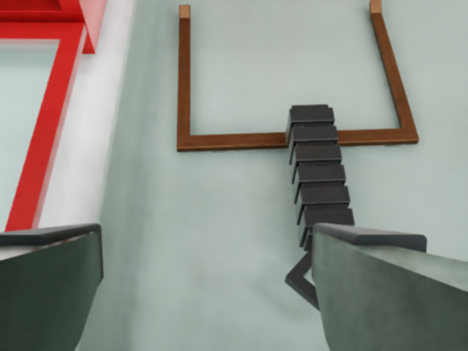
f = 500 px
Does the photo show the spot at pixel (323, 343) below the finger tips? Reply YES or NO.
YES.
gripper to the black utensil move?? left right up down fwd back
Right by 2.9 cm, up by 0.5 cm, forward by 4.4 cm.
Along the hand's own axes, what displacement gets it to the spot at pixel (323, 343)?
Right by 3.3 cm, down by 4.2 cm, forward by 4.4 cm.
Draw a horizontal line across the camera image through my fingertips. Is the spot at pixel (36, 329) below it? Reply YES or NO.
YES.
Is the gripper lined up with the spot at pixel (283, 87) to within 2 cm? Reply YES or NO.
NO.
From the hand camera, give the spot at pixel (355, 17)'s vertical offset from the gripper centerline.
Up by 6.5 cm.
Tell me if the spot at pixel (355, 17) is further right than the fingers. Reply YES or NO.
YES.
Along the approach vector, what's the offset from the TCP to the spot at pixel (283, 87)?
Roughly 11.5 cm.
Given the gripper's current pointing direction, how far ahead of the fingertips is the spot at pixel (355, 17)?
Roughly 14.5 cm.
